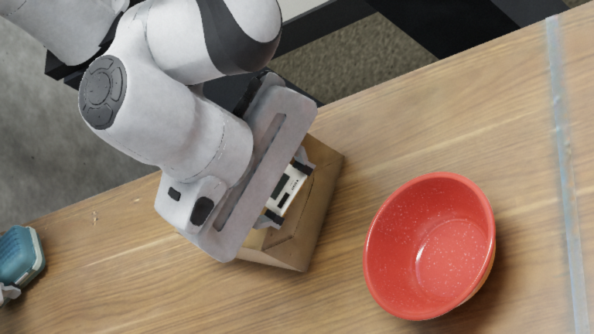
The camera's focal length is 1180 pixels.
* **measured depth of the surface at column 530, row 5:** 180 centimetres.
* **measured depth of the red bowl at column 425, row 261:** 128 centimetres.
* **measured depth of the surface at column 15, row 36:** 243 centimetres.
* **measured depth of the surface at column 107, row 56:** 113 centimetres.
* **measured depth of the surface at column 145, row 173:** 262 centimetres.
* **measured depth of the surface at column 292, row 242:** 136 centimetres.
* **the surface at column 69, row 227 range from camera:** 172 centimetres.
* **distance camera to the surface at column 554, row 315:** 116 centimetres.
